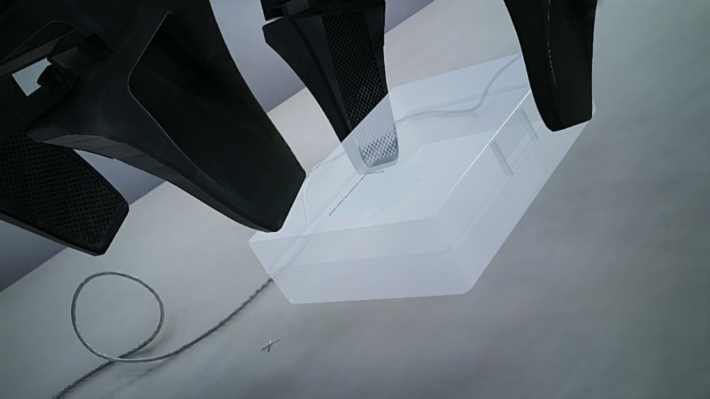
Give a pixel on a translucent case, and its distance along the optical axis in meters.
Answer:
(435,172), 0.324 meters

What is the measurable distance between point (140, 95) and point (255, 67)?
1.965ft

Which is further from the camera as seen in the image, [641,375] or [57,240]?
[57,240]

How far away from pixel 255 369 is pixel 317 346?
0.033 m

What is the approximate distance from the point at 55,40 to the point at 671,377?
20.5 cm

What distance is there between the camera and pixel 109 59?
0.223 metres

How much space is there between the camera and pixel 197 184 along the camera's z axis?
253 millimetres

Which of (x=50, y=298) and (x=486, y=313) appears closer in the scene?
(x=486, y=313)

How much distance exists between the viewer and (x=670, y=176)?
1.362ft

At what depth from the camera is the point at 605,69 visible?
0.550m

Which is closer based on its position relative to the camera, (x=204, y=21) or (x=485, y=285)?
(x=204, y=21)

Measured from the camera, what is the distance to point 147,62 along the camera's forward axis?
250mm

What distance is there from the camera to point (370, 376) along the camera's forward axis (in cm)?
40.0

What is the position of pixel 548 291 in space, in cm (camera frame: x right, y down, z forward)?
(7.5, 3.5, 38.7)

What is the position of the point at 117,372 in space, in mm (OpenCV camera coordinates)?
(-126, 92, 534)

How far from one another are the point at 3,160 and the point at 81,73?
0.117 metres

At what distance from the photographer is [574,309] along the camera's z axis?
0.367 metres

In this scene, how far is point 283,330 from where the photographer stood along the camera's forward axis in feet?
1.559

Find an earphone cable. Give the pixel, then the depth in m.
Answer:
[120, 359], 0.512 m
